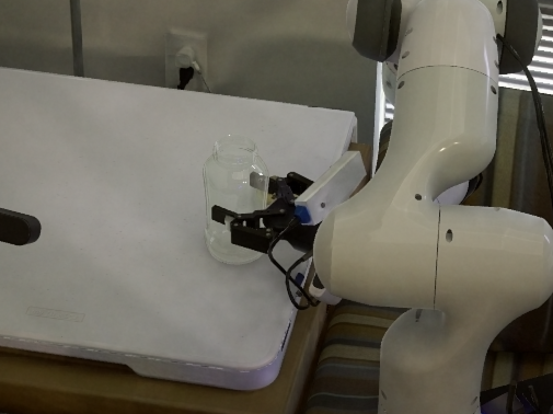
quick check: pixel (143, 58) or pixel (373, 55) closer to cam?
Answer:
In this photo, of pixel (143, 58) and pixel (373, 55), the one closer to the camera is pixel (373, 55).
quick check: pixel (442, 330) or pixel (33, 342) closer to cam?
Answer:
In this photo, of pixel (442, 330) and pixel (33, 342), the one closer to the camera is pixel (442, 330).
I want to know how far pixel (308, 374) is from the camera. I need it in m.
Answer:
Relative to the camera, pixel (308, 374) sits at a depth of 3.08 m.
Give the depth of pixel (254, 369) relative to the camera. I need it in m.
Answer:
Seen from the camera, pixel (254, 369) lies at a depth of 2.94 m.
